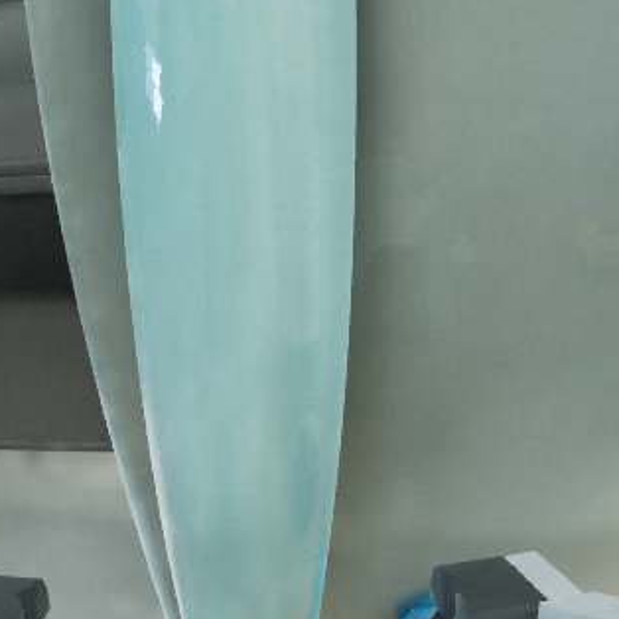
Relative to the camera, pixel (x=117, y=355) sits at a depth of 0.086 m.
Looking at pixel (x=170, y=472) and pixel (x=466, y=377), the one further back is pixel (x=466, y=377).
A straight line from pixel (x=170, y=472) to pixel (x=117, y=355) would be 0.027 m long.
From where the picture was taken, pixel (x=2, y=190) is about 0.308 m away.
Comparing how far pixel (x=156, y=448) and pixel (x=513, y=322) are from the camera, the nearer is pixel (x=156, y=448).
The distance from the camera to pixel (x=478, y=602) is 0.071 m.
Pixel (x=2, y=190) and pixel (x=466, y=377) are 0.288 m apart.
